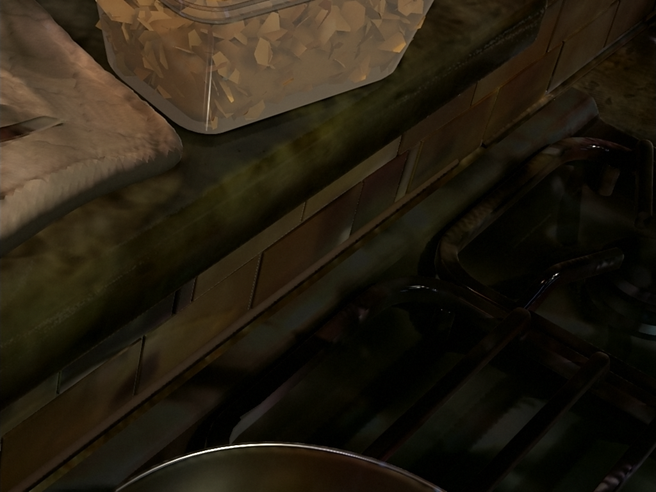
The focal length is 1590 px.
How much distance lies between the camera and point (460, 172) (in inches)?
40.28

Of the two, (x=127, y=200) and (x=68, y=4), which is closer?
(x=127, y=200)

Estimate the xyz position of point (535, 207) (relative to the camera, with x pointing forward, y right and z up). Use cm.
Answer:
(105.3, 13.7, 2.5)

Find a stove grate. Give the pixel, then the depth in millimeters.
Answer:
(477, 220), 975 millimeters

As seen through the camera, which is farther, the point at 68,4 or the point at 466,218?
the point at 466,218

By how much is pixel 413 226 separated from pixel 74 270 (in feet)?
1.18

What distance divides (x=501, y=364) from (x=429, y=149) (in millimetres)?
161

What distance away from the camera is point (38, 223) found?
65.2 cm

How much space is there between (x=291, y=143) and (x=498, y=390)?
0.23m

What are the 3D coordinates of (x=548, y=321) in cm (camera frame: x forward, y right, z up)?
(90.7, 12.5, -4.3)

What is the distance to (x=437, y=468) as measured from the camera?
2.771ft

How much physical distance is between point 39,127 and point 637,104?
2.128 ft

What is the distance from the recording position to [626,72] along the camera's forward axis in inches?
48.26

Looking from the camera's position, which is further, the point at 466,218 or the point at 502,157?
the point at 502,157

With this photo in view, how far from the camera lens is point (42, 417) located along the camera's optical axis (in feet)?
2.45

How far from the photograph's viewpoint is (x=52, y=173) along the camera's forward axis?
0.66m

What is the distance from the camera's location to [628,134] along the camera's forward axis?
3.713 feet

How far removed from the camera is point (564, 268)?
0.91m
